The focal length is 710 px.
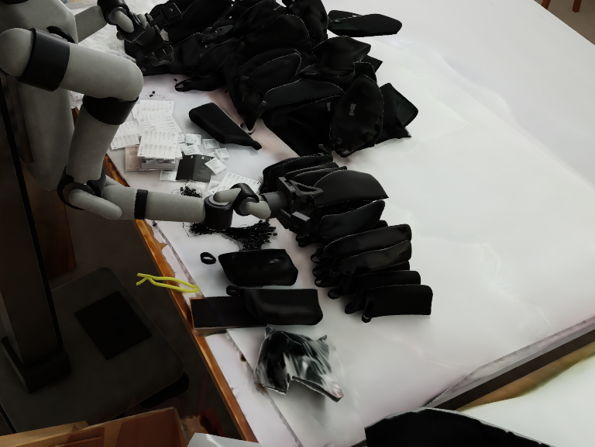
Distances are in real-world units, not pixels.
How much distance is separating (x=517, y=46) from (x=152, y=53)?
49.18 inches

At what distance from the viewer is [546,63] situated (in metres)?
2.340

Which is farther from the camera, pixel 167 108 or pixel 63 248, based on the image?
pixel 63 248

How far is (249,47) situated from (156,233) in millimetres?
650

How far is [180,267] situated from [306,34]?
0.828 m

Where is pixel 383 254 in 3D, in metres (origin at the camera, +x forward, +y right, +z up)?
(1.467, 0.177, -0.063)

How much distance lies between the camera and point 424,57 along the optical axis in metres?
2.290

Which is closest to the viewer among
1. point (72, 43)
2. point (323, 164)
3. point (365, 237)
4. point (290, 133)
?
point (72, 43)

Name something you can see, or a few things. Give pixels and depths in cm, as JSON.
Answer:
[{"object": "black pouch", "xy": [195, 46], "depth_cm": 203.6}]

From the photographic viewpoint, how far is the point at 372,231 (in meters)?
1.495

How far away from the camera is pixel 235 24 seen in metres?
2.074

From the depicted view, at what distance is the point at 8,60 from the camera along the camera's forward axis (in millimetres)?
1182

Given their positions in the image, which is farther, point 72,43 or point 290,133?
point 290,133

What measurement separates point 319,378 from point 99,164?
0.601 meters

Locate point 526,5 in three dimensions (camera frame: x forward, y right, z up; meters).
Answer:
(2.596, 0.832, 0.790)

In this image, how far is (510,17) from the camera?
8.285 ft

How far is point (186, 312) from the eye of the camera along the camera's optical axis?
151.2cm

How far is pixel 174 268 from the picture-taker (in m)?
1.591
